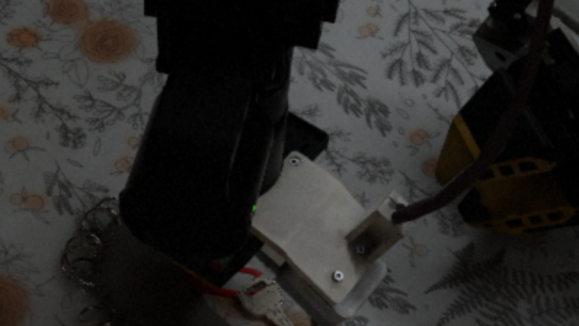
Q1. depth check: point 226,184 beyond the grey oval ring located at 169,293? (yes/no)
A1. no

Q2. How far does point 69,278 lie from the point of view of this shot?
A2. 77.9 cm

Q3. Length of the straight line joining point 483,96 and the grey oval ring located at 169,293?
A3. 20.9 cm

